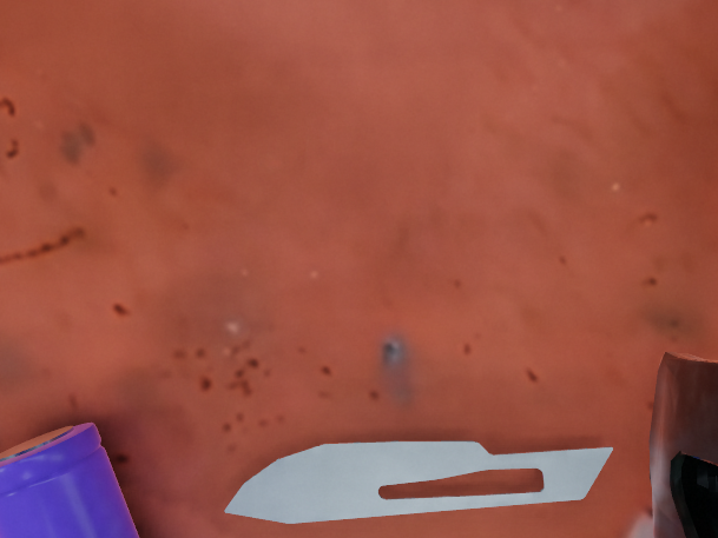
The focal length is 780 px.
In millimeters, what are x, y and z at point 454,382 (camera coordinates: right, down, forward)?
(15, 17, 121)

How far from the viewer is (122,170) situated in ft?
0.397

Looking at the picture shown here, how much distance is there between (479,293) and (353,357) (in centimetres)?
2.2

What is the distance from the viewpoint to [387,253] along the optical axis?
0.120 metres

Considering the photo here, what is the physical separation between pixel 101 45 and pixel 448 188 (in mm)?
57

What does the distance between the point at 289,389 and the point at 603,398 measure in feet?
0.159

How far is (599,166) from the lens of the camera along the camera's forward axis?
0.387ft

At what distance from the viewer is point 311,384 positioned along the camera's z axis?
4.80 inches

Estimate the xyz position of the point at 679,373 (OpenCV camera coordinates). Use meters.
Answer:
(0.031, 0.010, 0.075)

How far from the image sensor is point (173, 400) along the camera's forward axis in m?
0.123

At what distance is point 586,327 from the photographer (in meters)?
0.120

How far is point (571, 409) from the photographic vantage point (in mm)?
120

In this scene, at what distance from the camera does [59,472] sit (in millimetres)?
108
